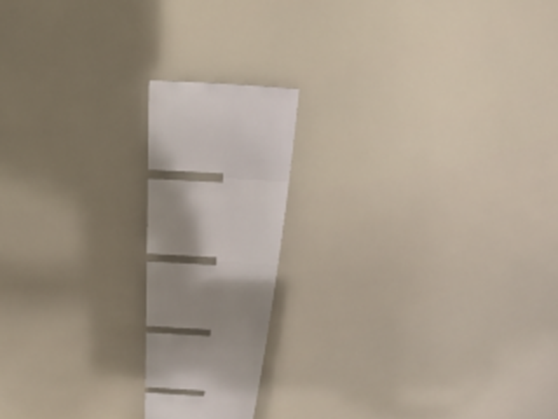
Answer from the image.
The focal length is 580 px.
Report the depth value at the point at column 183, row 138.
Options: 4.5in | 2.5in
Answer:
4.5in
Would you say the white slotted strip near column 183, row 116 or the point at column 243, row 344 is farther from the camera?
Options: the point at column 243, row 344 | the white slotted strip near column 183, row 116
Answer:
the point at column 243, row 344
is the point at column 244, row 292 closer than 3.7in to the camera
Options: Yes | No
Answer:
No
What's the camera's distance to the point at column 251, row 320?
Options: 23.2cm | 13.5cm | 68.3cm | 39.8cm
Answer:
13.5cm
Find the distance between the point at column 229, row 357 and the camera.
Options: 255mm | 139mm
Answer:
139mm
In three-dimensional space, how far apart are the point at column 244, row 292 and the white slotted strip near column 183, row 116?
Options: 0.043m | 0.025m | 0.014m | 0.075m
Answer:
0.043m
